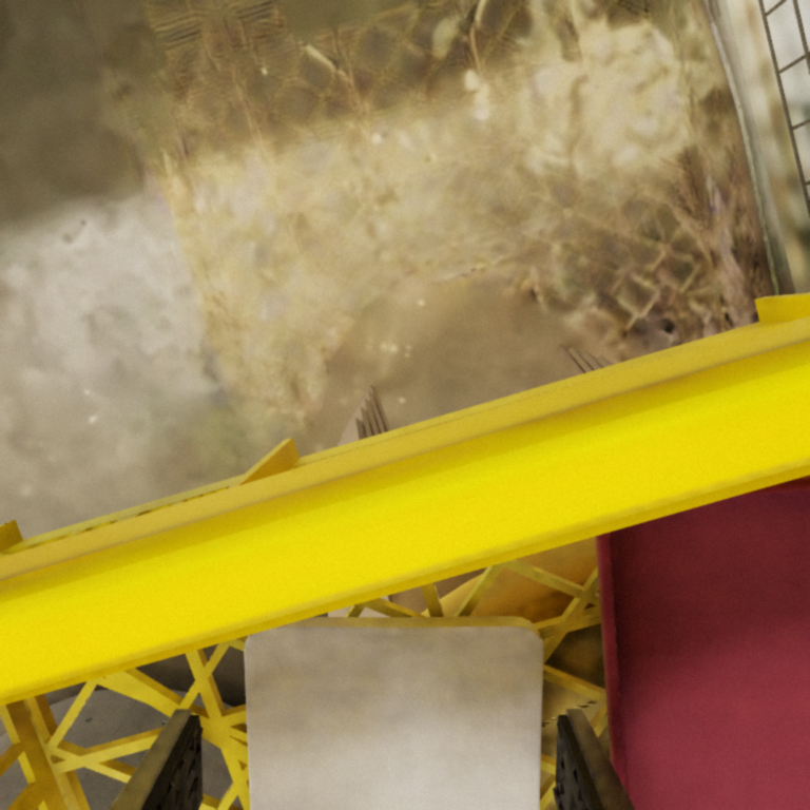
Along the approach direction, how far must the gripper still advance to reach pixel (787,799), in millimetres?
about 10 mm
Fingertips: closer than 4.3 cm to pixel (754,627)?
no
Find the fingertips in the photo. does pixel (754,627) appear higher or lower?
higher
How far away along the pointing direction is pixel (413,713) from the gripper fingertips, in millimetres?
about 7 mm
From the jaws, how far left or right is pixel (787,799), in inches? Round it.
4 in right
